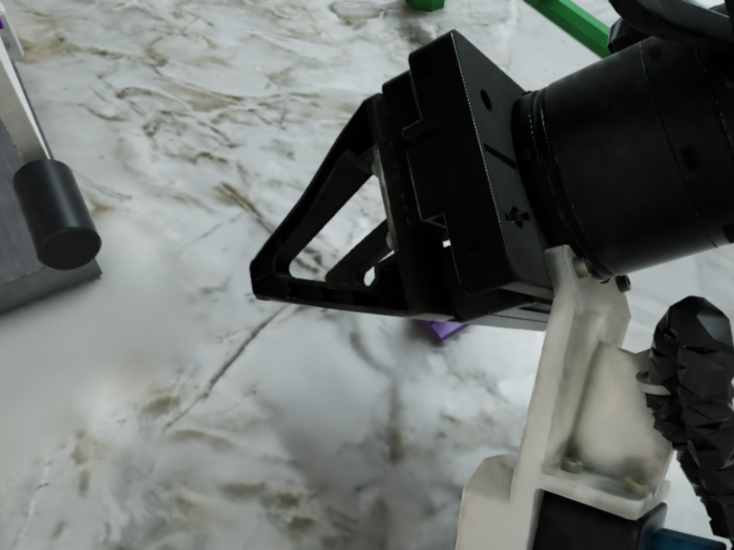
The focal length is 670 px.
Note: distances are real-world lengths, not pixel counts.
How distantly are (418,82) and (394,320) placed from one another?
165 millimetres

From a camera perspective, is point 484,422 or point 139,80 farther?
point 139,80

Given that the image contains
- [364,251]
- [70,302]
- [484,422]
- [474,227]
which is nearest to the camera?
[474,227]

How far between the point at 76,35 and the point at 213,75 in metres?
0.098

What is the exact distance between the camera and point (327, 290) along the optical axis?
0.209 m

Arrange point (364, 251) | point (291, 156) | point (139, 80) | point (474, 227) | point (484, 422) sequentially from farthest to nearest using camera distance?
1. point (139, 80)
2. point (291, 156)
3. point (484, 422)
4. point (364, 251)
5. point (474, 227)

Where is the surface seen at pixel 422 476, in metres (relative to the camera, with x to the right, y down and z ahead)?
(0.023, 0.081, 0.270)

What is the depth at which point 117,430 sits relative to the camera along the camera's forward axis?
276 mm

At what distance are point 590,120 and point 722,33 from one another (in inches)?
1.27

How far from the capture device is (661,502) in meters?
0.176

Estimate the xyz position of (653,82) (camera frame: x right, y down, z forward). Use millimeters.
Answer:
(66, -44, 153)

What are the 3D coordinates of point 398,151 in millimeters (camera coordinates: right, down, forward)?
(8, -32, 175)

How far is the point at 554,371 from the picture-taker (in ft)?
0.533

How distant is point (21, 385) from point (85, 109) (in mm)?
176

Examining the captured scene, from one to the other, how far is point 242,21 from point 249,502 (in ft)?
1.042

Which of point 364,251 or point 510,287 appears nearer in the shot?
point 510,287

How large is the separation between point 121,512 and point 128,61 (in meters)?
0.279

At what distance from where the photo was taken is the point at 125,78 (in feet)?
1.332

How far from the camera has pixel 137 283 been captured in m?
0.319

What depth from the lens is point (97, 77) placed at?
405 mm

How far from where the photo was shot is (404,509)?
262mm

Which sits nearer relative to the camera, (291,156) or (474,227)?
(474,227)

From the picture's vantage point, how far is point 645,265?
17.4 centimetres
